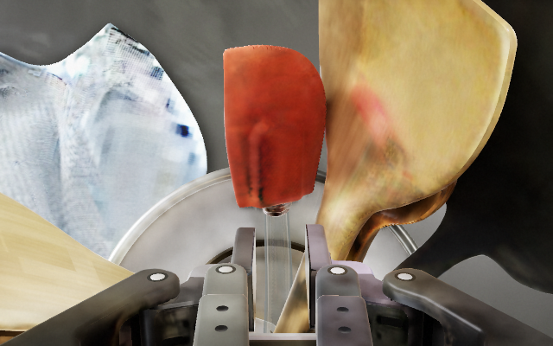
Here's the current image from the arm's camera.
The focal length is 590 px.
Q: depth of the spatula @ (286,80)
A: 212 mm
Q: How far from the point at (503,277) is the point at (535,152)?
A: 245 mm
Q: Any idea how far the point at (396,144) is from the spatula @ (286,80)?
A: 45 mm
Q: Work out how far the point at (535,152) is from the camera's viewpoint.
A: 176 mm
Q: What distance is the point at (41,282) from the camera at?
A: 179 mm
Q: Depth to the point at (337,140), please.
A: 228 mm
